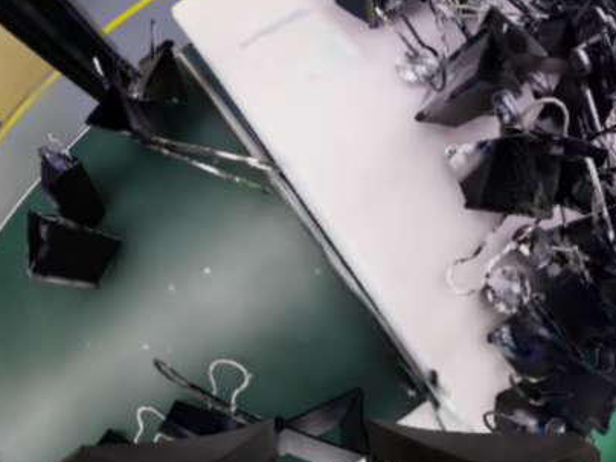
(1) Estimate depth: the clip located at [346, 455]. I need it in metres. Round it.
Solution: approx. 0.09 metres
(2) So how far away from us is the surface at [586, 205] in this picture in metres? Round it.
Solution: approx. 0.10 metres
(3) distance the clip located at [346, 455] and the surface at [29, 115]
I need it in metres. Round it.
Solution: approx. 1.59 metres
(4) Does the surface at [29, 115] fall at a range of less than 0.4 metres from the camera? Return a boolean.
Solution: false
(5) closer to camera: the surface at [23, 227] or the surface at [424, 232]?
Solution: the surface at [424, 232]
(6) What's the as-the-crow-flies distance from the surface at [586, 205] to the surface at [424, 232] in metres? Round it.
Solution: approx. 0.08 metres
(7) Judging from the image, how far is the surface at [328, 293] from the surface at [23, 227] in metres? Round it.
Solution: approx. 0.21 metres
